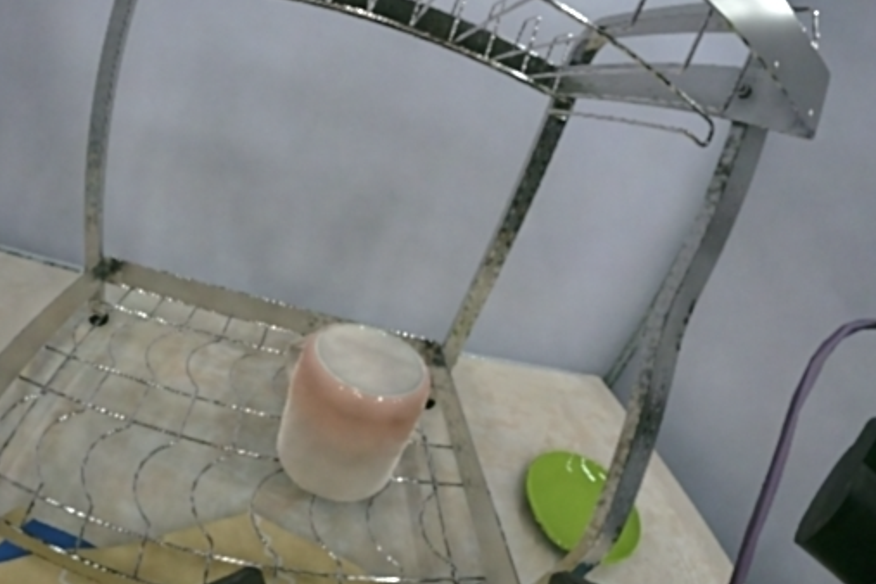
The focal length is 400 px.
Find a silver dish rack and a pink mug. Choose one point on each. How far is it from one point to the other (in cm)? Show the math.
Silver dish rack: pixel (750, 92), depth ≈ 11.0 cm
Pink mug: pixel (358, 413), depth ≈ 20.1 cm
Difference in the image plane ≈ 23.0 cm
Depth difference = 20.1 - 11.0 = 9.1 cm
Distance = sqrt(difference in the image plane^2 + depth difference^2) = sqrt(23.0^2 + 9.1^2) = 24.7 cm
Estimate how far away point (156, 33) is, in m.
0.32
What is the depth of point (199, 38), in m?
0.33
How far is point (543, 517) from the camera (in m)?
0.33
